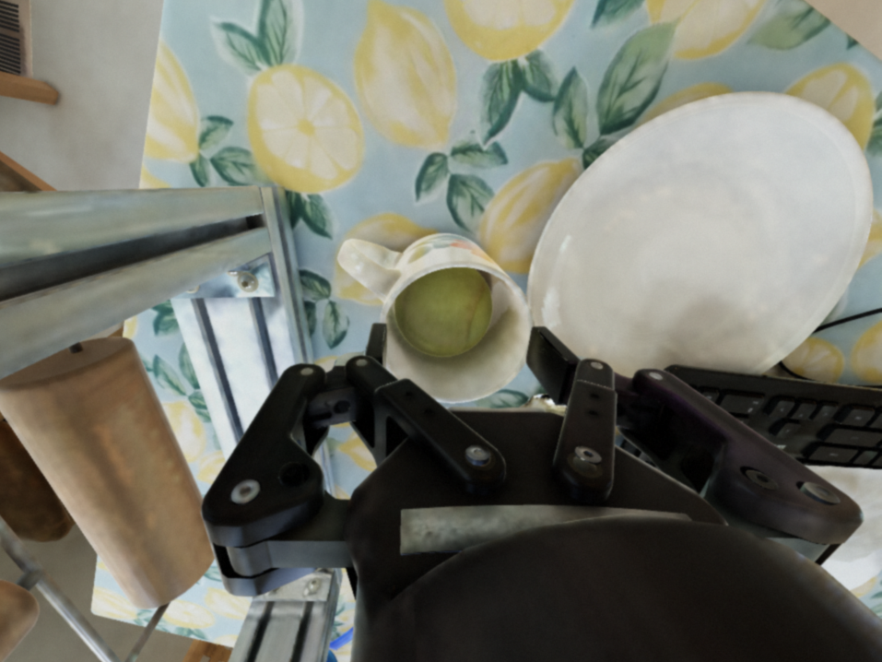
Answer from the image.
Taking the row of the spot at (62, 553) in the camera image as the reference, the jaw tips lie above it.
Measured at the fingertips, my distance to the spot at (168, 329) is 26.0 centimeters.
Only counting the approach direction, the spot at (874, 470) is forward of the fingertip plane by 3.8 centimeters.
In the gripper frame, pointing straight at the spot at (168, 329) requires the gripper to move down.
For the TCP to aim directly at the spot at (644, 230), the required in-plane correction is 14.8 centimeters to the right and 4.3 centimeters up.
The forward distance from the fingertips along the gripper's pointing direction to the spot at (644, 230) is 8.0 centimeters.
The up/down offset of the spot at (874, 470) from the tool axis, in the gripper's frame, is 15.6 centimeters down.
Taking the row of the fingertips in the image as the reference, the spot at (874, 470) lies below it.
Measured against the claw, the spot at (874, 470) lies right.
